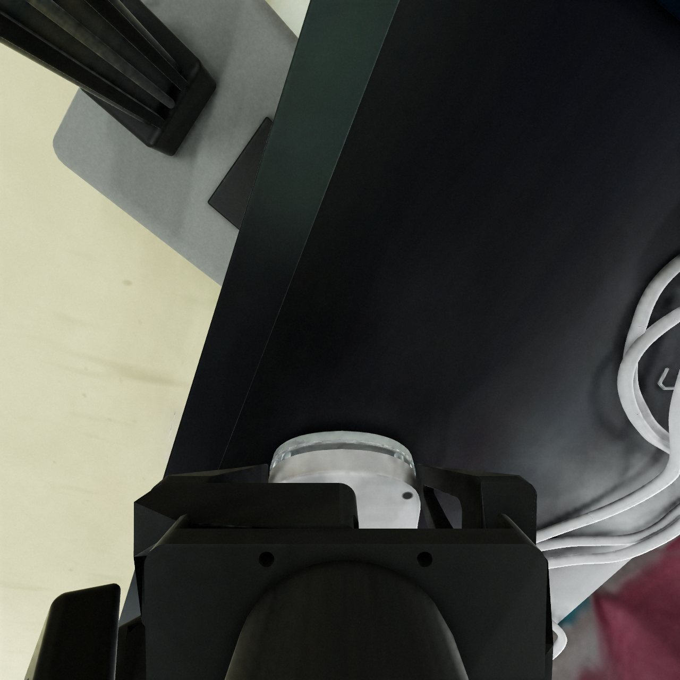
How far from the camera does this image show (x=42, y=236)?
797 millimetres

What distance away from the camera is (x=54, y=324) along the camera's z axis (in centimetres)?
88.5

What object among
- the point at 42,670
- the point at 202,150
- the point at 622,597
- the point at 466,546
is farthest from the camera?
the point at 202,150

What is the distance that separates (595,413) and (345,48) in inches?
10.20

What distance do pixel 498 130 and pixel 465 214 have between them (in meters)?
0.038

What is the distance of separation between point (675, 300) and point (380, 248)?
181 millimetres

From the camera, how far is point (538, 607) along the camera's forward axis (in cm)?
7.5

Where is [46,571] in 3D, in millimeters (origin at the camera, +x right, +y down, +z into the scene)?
(-1254, 989, 1268)

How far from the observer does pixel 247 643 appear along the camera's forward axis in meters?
0.064

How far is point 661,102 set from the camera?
0.140 metres

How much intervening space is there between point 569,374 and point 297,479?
0.600 ft

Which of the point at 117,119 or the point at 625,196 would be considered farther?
the point at 117,119

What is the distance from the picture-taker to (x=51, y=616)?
11.2 cm

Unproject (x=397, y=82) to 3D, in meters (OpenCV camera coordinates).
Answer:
(0.026, -0.115, 0.132)

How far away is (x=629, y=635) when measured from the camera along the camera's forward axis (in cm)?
25.2

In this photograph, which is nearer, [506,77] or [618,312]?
[506,77]

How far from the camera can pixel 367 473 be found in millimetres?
163
